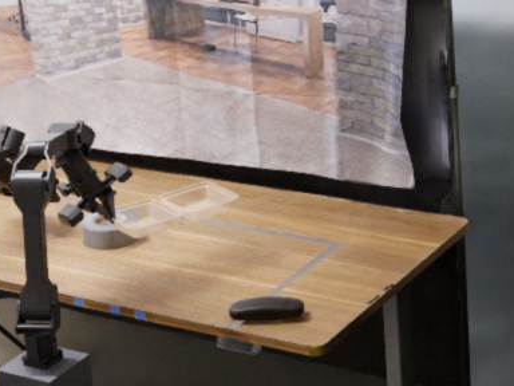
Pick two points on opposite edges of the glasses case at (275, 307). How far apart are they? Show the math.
Actual span ≈ 16.2 cm
Edge pixels: (228, 310), (303, 306)
Apparent span = √((303 − 228)² + (310 − 306)²) = 75 px
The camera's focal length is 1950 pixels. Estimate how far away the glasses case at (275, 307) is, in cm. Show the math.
Depth = focal length × actual span / apparent span = 1950 × 16.2 / 75 = 421.2 cm
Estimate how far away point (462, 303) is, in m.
4.777
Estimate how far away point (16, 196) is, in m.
4.027
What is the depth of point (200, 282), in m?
4.430
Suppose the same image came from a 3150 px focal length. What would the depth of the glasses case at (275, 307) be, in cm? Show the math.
Depth = focal length × actual span / apparent span = 3150 × 16.2 / 75 = 680.4 cm
